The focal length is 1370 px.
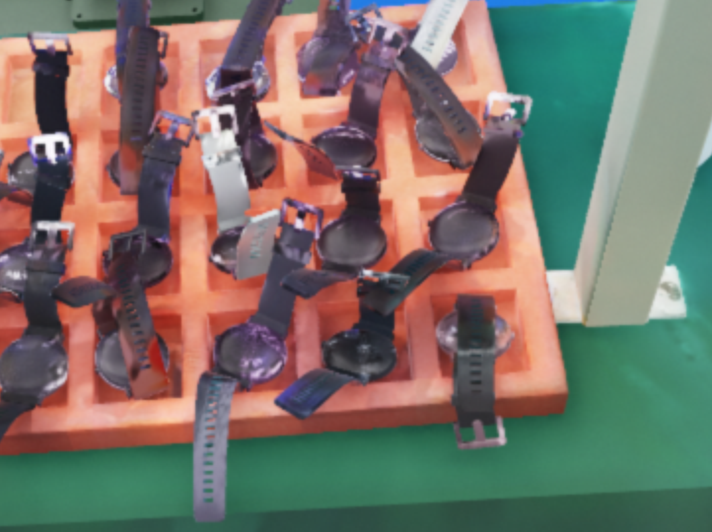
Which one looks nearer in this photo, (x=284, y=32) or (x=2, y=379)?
(x=2, y=379)

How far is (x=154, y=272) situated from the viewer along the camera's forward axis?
858 mm

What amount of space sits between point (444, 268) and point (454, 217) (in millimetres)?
33

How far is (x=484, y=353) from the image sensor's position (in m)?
0.787

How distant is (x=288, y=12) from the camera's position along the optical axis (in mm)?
1761

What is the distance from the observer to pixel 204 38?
38.65 inches

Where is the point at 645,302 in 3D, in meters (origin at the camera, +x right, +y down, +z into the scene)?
(0.175, 0.022, 0.844)

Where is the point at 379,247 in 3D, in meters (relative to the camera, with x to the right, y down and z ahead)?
(0.015, -0.012, 0.870)

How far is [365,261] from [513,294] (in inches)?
3.70

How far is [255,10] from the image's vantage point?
97.6cm

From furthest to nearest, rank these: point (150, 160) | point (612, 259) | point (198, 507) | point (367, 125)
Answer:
point (367, 125) → point (150, 160) → point (612, 259) → point (198, 507)

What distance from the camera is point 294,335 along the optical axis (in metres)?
0.849

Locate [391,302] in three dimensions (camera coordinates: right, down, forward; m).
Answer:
(0.020, 0.021, 0.793)

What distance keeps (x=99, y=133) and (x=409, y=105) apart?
212mm

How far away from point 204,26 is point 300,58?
0.255 feet

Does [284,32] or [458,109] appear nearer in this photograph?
[458,109]

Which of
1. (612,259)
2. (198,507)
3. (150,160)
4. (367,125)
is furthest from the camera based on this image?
(367,125)

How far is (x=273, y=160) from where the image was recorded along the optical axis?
91.6 centimetres

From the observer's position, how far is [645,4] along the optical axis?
0.681 m

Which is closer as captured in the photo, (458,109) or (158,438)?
(158,438)

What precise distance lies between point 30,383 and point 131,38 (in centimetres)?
25.3

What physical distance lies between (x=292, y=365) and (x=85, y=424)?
0.432 feet

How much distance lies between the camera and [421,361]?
82.1 centimetres
